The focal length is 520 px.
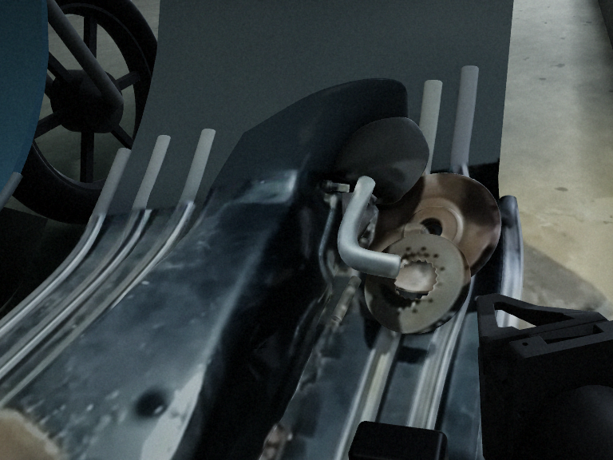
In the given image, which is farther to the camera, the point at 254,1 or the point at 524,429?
the point at 254,1

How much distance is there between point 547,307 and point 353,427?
0.519 feet

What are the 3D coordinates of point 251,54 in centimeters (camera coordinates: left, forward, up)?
(6.4, 60.8, 20.4)

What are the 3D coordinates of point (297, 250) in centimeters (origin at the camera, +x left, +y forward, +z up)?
(0.7, 40.4, -1.6)

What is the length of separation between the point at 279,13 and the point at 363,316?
364mm

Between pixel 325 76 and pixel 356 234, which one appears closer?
pixel 356 234

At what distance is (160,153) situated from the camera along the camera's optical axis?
0.615 meters

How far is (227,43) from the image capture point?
61.9cm

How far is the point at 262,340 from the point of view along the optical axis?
390 mm

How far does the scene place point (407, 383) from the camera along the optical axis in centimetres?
38.7

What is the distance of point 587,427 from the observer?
209 millimetres

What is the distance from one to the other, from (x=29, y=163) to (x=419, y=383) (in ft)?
2.630

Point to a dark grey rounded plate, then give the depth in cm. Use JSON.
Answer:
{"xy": [386, 144], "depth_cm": 45.3}

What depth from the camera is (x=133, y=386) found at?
32.0 centimetres

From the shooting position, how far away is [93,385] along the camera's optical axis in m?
0.325

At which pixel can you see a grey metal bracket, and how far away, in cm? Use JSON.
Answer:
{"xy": [360, 204], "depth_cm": 41.0}

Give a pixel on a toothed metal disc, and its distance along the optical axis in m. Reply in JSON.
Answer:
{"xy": [381, 298], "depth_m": 0.432}

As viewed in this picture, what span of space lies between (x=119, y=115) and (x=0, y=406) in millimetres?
800

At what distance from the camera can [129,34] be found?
1.131 m

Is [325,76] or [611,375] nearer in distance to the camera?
[611,375]
